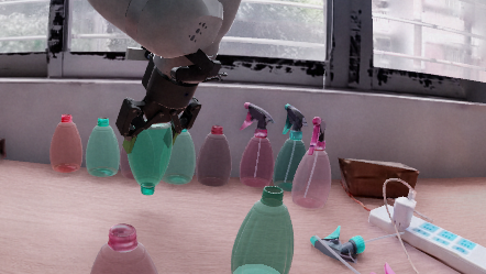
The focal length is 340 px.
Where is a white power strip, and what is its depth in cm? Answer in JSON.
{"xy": [446, 249], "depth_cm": 43.8}
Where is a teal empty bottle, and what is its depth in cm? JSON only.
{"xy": [151, 143], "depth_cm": 56.9}
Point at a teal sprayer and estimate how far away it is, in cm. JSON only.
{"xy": [357, 240], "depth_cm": 48.5}
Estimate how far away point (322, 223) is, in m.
0.604
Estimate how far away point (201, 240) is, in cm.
53.6
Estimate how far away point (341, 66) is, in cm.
86.7
